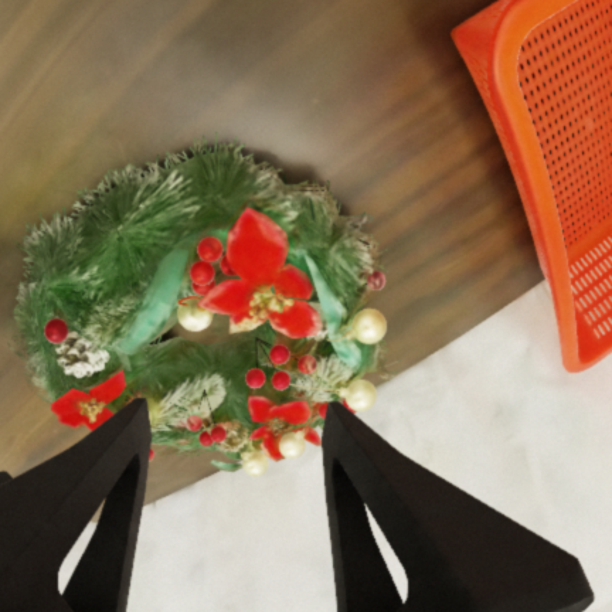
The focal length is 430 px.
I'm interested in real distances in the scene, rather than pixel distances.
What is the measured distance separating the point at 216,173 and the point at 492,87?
0.550ft

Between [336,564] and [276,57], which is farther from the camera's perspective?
[276,57]

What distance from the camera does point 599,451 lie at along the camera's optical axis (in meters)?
0.299

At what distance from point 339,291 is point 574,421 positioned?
0.853 ft

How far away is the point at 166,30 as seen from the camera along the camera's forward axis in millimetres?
207

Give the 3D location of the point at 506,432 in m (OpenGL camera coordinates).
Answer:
(0.197, -0.116, -0.372)

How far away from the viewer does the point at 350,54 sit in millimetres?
240

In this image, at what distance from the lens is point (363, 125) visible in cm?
27.4

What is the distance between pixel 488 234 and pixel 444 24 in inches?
7.20

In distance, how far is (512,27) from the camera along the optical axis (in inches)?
5.52

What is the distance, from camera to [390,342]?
1.388ft

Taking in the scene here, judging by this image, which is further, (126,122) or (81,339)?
(81,339)

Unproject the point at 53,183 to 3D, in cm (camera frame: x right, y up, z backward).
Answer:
(-16.9, 8.8, -24.9)

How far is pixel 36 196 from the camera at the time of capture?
25.1 centimetres

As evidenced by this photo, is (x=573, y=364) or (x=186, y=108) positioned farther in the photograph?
(x=573, y=364)

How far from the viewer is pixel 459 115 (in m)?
0.280

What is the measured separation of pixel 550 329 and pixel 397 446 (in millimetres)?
203
